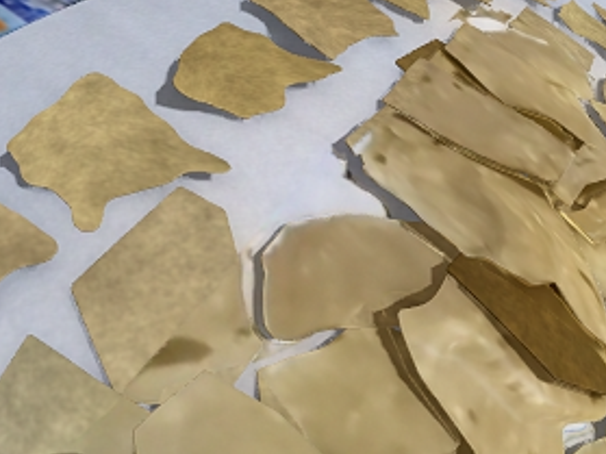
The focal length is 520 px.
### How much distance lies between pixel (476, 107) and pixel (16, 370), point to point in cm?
About 28.5 cm.

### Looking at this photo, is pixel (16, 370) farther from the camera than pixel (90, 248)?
no

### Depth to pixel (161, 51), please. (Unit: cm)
The depth is 28.9 cm.

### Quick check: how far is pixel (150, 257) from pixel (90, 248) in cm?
approx 2.8 cm

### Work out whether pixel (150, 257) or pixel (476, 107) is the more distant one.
Farther: pixel (476, 107)

